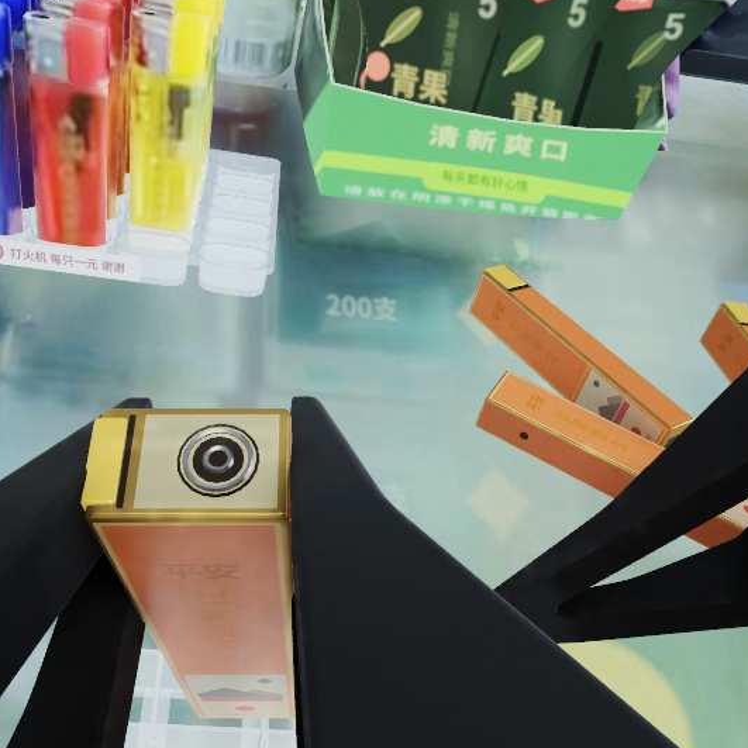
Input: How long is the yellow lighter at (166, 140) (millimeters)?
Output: About 69mm, I think.
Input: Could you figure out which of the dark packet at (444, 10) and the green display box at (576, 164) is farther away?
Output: That would be the green display box.
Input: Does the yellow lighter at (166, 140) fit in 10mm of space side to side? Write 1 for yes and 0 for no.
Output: 0
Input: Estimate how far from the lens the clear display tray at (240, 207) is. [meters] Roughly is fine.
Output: Estimated at 0.30m.
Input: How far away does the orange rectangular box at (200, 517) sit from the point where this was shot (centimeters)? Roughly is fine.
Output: 7cm or so.
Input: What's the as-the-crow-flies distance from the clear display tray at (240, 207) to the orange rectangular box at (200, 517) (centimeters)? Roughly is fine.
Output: ~24cm
